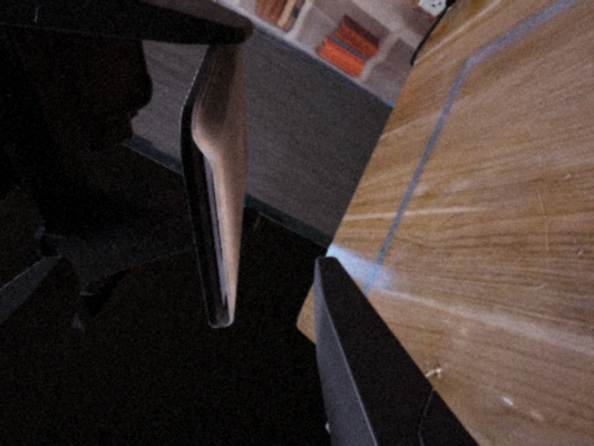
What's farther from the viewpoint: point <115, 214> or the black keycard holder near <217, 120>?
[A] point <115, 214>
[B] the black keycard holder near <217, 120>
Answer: A
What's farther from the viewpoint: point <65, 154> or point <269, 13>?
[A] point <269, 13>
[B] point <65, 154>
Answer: A
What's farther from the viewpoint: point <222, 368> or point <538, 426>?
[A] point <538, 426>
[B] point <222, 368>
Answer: B
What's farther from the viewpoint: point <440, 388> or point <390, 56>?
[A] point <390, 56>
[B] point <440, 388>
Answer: A
